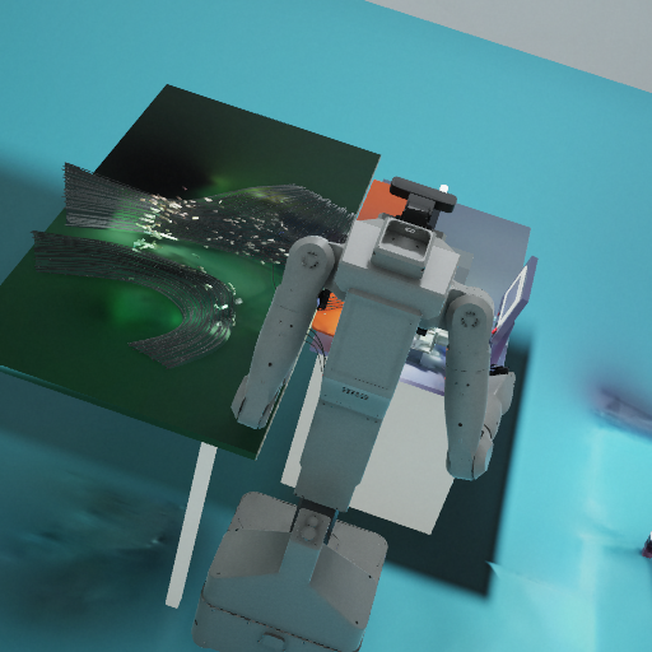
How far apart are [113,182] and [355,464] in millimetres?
1398

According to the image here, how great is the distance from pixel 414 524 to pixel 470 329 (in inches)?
55.38

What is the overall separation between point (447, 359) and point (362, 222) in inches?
17.75

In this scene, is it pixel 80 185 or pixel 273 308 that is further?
pixel 80 185

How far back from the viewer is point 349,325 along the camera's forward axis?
279.5cm

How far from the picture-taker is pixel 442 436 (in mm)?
3893

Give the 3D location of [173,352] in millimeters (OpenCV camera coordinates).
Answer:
(-442, 76, 3378)

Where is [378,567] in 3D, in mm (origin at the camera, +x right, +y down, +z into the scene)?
(167, 762, 3675)

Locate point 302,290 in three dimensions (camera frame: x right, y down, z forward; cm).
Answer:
(-6.0, -8.9, 296.2)

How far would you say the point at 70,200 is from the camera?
12.660 ft

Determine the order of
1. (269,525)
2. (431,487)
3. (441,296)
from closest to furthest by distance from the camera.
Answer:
(441,296), (269,525), (431,487)

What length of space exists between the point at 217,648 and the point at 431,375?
42.99 inches

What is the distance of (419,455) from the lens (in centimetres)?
396.6

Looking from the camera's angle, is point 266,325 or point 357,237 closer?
point 357,237

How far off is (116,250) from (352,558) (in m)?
1.227

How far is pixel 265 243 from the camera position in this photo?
152.44 inches

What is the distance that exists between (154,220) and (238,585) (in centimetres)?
125.8

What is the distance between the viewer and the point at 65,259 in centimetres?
359.4

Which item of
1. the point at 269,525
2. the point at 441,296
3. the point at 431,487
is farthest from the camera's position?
the point at 431,487

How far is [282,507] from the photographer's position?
3779 mm

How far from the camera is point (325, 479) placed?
3.335m

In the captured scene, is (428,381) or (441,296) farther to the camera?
(428,381)

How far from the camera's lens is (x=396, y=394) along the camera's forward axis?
3.838 meters
